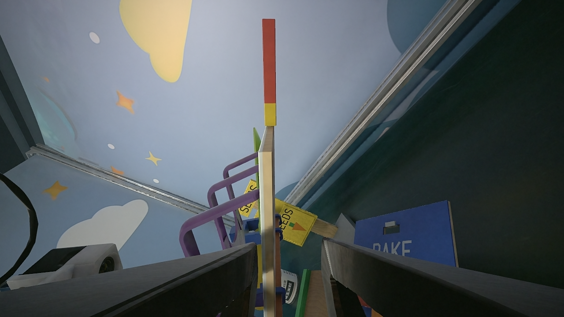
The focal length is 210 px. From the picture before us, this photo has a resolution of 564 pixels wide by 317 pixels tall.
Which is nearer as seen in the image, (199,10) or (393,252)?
(393,252)

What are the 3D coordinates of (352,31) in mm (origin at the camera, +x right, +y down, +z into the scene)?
(131, -234, 390)

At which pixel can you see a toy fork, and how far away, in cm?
[193, 249], 8.1 cm

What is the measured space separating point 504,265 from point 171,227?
0.856 meters

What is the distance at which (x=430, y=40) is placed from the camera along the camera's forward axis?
1.087ft

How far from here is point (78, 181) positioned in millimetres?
741

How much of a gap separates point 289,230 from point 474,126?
33.4cm

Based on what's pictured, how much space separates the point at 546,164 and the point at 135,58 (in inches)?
27.58

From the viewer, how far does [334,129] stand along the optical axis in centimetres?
52.4

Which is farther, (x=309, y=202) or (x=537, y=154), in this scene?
(x=309, y=202)

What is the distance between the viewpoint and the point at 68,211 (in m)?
0.674

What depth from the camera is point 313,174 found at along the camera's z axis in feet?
1.823

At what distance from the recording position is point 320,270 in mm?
342

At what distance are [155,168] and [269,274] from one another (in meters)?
0.804

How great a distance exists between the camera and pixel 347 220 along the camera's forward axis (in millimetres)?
447

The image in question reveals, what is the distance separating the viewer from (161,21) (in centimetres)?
42.9

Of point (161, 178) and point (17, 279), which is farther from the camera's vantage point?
point (161, 178)

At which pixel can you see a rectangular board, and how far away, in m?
(265, 149), 0.062 m

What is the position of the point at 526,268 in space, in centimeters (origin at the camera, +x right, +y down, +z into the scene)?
(22.2, 10.0, 19.2)
